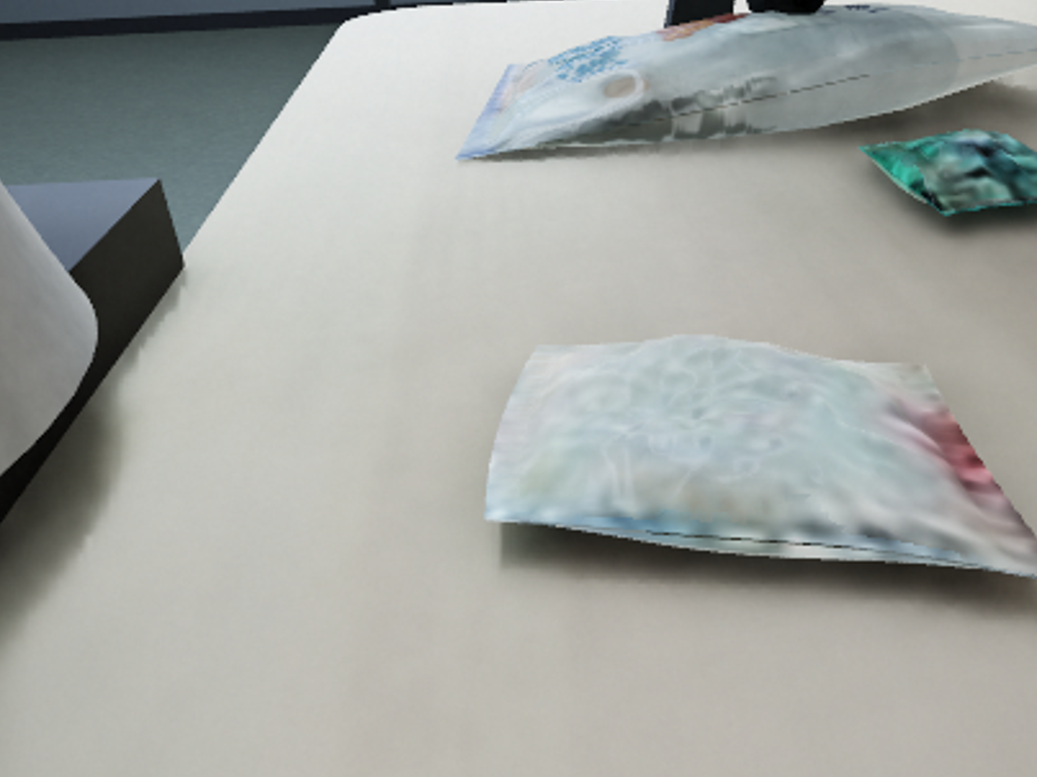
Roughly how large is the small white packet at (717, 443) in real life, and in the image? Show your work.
Real span ≈ 6.6 cm
Endpoints: (501, 416), (992, 478)
Span in pixels = √((992 − 501)² + (478 − 416)²) = 495 px
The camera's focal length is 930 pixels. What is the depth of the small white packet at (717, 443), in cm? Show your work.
Depth = focal length × real span / span in pixels = 930 × 6.6 / 495 = 12.4 cm
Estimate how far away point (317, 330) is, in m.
0.172
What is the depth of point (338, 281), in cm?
19.0
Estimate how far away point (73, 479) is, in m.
0.133
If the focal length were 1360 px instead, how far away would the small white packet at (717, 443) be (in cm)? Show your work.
Depth = focal length × real span / span in pixels = 1360 × 6.6 / 495 = 18.1 cm
